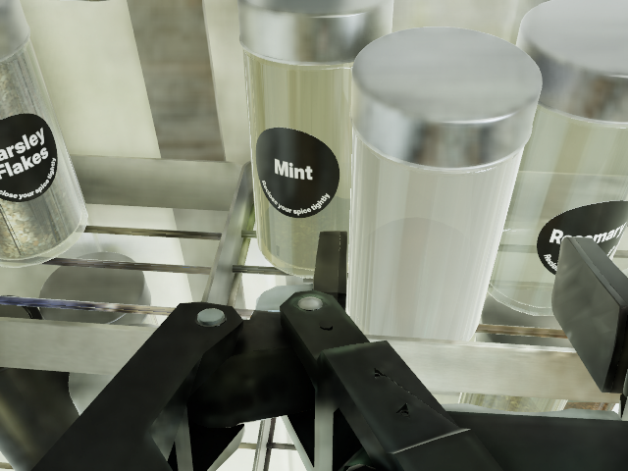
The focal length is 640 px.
| the spice jar near (440, 191) depth value | 5.9 inches |
| the spice jar near (440, 191)–pixel (406, 426) distance | 3.0 inches |
| far object pixel (561, 11) vs pixel (186, 134) | Pixel (186, 134) |
| distance camera to pixel (70, 55) | 9.0 inches |
| pixel (406, 426) depth | 3.3 inches |
